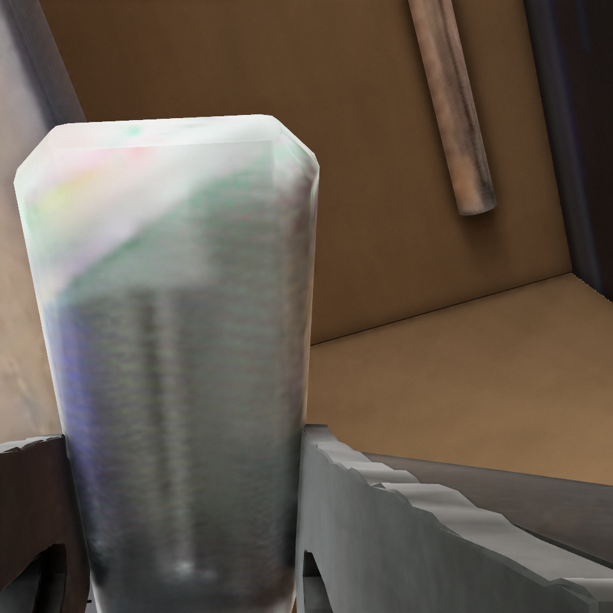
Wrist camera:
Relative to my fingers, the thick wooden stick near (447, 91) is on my right.
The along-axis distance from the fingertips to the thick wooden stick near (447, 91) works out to 6.1in.
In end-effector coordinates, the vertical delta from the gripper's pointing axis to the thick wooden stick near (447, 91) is 1.5in up.
